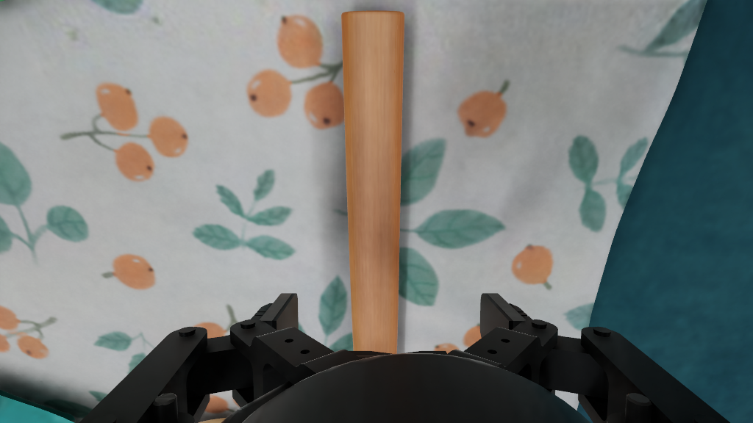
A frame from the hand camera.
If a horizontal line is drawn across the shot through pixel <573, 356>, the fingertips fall above it.
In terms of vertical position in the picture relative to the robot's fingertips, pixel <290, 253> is further up.
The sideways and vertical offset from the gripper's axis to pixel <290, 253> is 5.6 cm to the left and 1.9 cm up.
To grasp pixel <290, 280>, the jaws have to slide left.
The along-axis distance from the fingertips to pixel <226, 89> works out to 1.0 cm.
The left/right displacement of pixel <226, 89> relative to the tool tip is 7.9 cm to the left.
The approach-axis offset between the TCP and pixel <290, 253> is 4.1 cm.
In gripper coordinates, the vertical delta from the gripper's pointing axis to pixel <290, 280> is 0.1 cm up.
